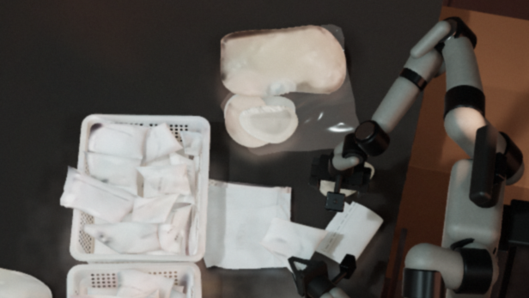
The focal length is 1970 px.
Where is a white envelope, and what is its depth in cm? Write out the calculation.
Location: (295, 240)
Endpoints: (269, 224), (313, 253)
Size in pixels = √((313 - 269)² + (253 - 224)²) = 53 px
Physical size ≈ 12.2 cm
Depth = focal length · physical size / size in pixels = 1970 · 12.2 / 53 = 453.5 cm
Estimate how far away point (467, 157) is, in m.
5.036
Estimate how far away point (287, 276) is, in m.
4.622
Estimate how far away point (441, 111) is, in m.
5.116
